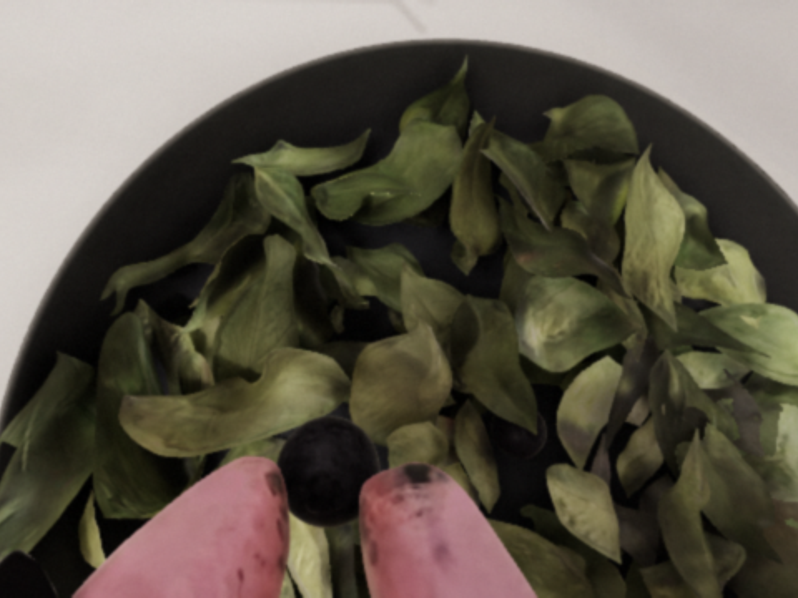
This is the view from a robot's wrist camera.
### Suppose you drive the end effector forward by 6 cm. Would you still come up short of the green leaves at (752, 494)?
No

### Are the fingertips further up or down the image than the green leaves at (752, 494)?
Up

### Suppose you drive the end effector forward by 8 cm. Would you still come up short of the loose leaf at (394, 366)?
No

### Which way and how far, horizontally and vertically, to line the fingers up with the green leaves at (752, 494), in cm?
Right 13.0 cm, down 5.7 cm

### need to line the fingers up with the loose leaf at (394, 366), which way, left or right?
Right

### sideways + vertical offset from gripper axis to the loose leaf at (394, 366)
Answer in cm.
Right 2.2 cm, down 1.3 cm

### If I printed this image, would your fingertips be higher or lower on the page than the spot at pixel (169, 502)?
Higher

